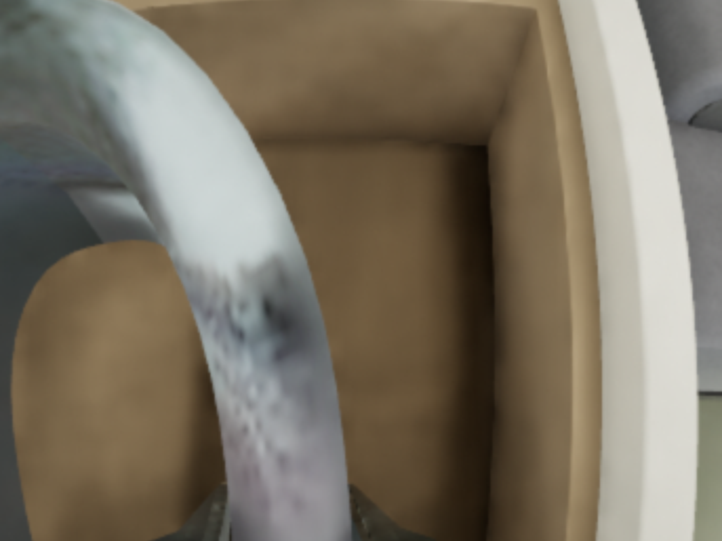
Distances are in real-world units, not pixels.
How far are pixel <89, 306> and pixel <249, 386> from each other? 21.6 centimetres
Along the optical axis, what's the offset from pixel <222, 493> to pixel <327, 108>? 17.6 centimetres
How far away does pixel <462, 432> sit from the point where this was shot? 27.5 centimetres
